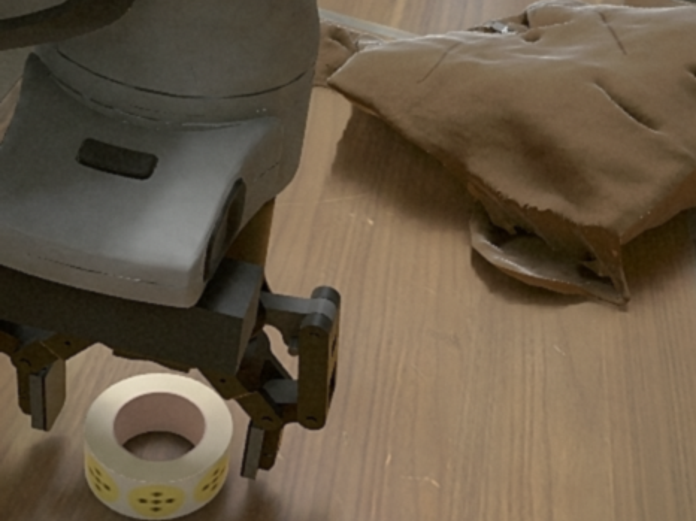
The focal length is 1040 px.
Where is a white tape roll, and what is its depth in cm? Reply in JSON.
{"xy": [103, 435], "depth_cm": 45.0}
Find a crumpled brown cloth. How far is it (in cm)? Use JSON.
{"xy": [602, 120], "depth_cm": 61.5}
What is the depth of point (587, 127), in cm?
61.1
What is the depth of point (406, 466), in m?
0.513
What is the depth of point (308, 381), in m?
0.416
